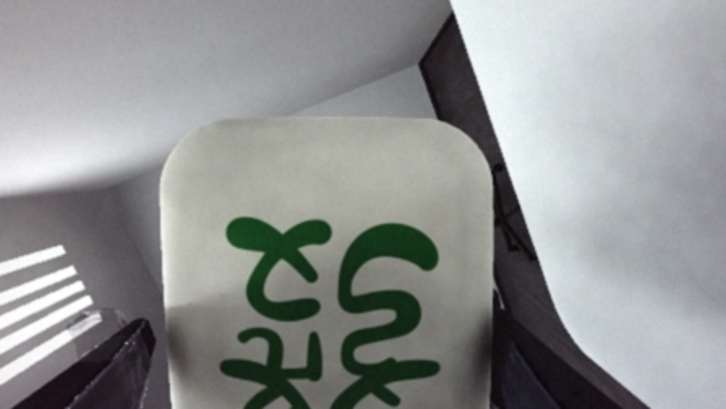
The photo places the spot at (548, 380) at a depth of 7.9 cm.
Relative to the camera, the spot at (175, 296) sits at a depth of 10.1 cm.
Of the spot at (76, 81) and the spot at (286, 265), the one in front from the camera's view is the spot at (286, 265).
The depth of the spot at (349, 164) is 9.7 cm.
The spot at (412, 340) lies at roughly 9.6 cm from the camera.
A string stretched from the spot at (347, 391) to the spot at (349, 164) would measure 5.3 cm.
The vector from the spot at (286, 265) to the spot at (548, 380) has a length of 6.0 cm.
